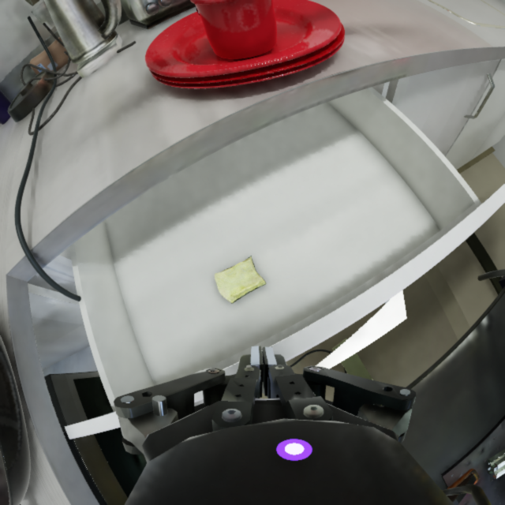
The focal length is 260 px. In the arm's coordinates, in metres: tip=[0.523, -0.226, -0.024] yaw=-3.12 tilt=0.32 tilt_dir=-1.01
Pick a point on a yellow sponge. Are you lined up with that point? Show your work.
Yellow sponge: pixel (246, 277)
Where the gripper would land: (266, 354)
Error right in the picture ≈ -0.045 m
Error up in the picture ≈ 0.098 m
Picture right, in the arm's axes = (cos(yaw), sin(yaw)) = (cos(-3.12), sin(-3.12)) = (-1.000, -0.022)
Picture up, in the arm's axes = (-sin(yaw), cos(yaw)) = (0.022, -1.000)
Move = error right · picture right + error up · picture up = -0.045 · (-1.000, -0.022) + 0.098 · (0.022, -1.000) = (0.047, -0.097) m
New position = tip + move = (0.523, -0.226) + (0.047, -0.097) = (0.570, -0.323) m
Length of the move = √(0.047² + (-0.097)²) = 0.108 m
Lined up (within 0.02 m)? 0.108 ≥ 0.02, so no
